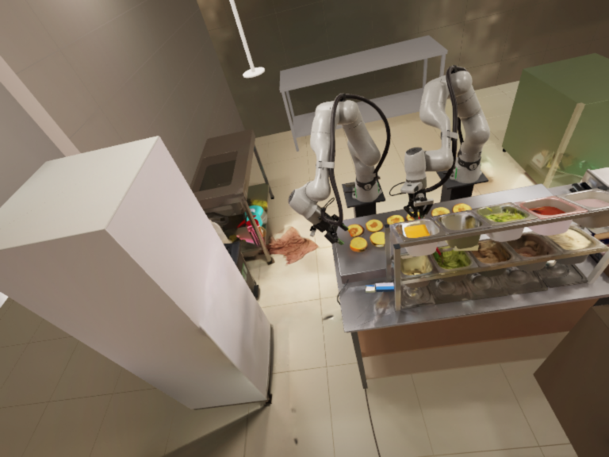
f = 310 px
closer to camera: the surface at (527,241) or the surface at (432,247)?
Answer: The surface at (432,247)
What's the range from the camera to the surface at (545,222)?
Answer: 1.12 m
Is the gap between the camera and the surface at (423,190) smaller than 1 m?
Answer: No
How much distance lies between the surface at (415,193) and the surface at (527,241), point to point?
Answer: 0.56 m
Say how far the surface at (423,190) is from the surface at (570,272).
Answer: 0.78 m
